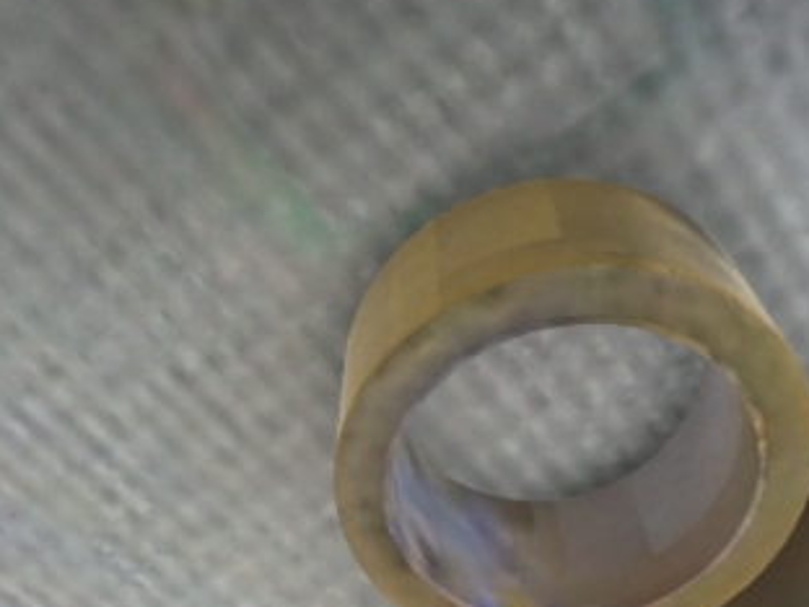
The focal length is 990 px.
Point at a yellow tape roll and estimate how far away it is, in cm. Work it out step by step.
Position in the image: (742, 416)
Edges: (356, 560), (754, 295)
Size in pixels = sqrt((754 - 356)**2 + (560 - 295)**2) = 478 px
True size ~ 9.6 cm
Distance from the camera = focal length * true size / size in pixels = 990 * 9.6 / 478 = 19.9 cm
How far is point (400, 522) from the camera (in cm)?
21.6
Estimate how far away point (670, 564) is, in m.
0.227
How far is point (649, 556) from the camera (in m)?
0.233
